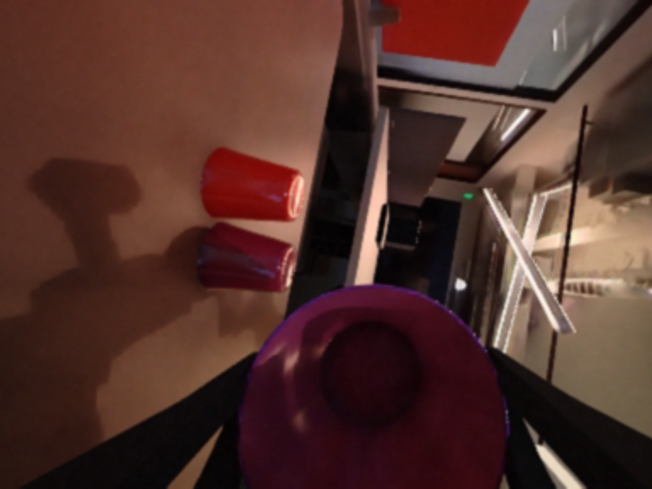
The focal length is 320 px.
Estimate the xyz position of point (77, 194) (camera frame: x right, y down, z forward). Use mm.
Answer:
(-144, -30, 213)

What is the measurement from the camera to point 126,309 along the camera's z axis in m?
0.266

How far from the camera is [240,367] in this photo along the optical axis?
99mm

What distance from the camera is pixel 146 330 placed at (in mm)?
292

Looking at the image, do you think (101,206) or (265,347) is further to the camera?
(101,206)

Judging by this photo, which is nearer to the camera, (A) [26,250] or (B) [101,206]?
(A) [26,250]

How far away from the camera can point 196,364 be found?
0.378m

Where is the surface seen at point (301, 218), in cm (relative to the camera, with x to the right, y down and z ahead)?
(-4.4, -5.4, 66.8)

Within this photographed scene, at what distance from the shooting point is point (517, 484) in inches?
3.08

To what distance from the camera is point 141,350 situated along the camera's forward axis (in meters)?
0.291

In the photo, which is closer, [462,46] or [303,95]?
[303,95]

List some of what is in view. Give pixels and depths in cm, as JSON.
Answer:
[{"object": "red cup", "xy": [275, 196], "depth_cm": 31.9}, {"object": "crimson cup", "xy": [255, 269], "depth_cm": 33.8}]

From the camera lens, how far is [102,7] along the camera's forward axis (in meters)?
0.206

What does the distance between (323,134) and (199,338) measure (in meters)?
1.032

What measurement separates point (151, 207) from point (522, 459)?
0.280 meters

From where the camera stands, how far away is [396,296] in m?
0.103

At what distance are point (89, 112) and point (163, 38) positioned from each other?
8.6 centimetres

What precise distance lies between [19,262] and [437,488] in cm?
22.4
